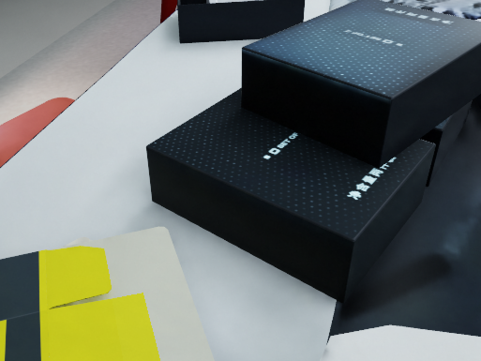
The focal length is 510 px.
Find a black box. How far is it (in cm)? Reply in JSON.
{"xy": [347, 88], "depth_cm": 33.8}
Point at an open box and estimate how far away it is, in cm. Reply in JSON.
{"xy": [281, 3], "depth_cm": 67.2}
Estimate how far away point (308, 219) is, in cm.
30.7
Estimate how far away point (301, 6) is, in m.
0.674
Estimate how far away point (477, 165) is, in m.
0.431
